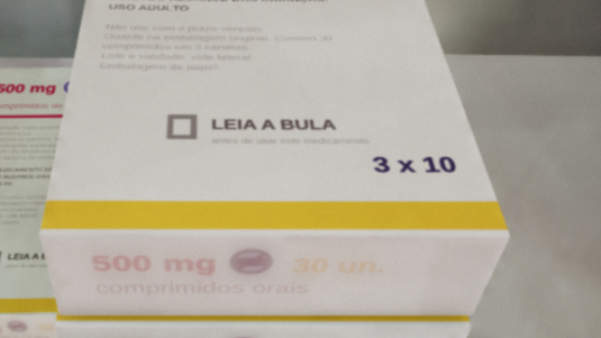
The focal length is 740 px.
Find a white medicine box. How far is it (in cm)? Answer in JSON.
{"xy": [254, 93], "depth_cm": 13.2}
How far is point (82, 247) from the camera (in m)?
0.111
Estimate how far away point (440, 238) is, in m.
0.110
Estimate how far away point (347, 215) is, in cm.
11.2
